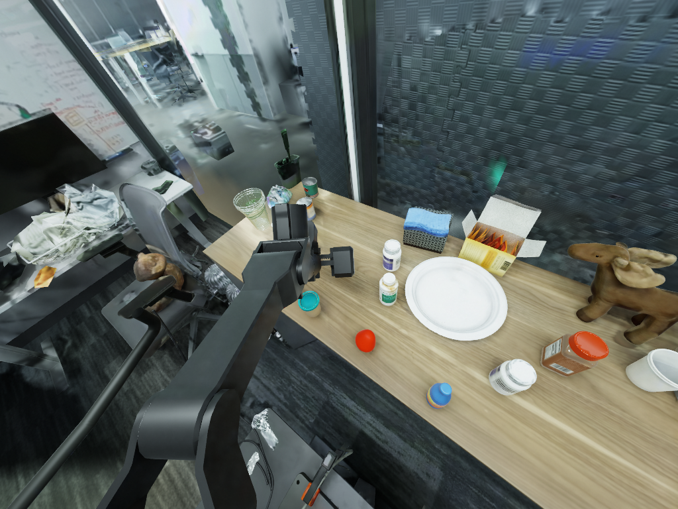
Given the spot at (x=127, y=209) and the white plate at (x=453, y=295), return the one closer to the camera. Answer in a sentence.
It looks like the white plate at (x=453, y=295) is nearer.
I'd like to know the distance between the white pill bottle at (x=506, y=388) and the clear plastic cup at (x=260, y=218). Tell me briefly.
Around 732 millimetres.
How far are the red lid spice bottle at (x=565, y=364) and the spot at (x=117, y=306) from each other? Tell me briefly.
Just about 1952 millimetres.
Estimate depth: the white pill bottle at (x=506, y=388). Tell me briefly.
About 406 millimetres from the camera.
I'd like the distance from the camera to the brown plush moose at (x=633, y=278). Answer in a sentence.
That's 389 millimetres.
